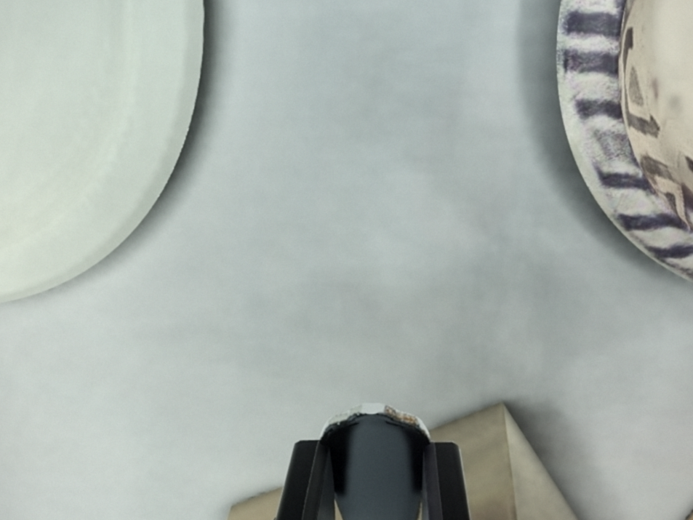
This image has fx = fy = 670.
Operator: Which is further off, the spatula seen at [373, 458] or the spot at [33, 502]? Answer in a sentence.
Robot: That would be the spot at [33, 502].
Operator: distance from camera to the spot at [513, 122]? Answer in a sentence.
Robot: It's 19.8 cm away.
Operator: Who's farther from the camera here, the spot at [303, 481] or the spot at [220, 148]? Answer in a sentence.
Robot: It's the spot at [220, 148].
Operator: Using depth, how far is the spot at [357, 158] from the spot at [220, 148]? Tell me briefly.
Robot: Around 4.3 cm, point to point.
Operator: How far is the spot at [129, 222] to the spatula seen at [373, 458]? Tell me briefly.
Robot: Around 12.9 cm.
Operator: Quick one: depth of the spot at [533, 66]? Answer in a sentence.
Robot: It's 18.9 cm away.
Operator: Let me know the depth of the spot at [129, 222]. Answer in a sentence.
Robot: The camera is 21.3 cm from the spot at [129, 222].
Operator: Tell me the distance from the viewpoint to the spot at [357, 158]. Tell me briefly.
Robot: Roughly 21.0 cm.
